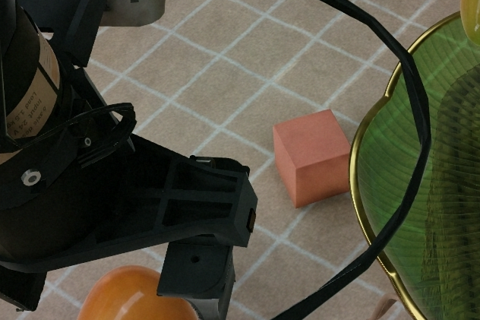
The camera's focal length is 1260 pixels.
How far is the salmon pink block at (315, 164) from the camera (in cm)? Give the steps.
Actual size ~ 4.7 cm
Opposite edges: (300, 117), (327, 198)
Size in the image = sqrt((327 - 300)**2 + (198 - 117)**2) = 85 px
Depth = focal length * actual size / size in the image = 1260 * 4.7 / 85 = 69.7 cm
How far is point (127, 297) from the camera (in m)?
0.59
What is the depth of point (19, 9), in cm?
36.6
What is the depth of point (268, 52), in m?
0.79
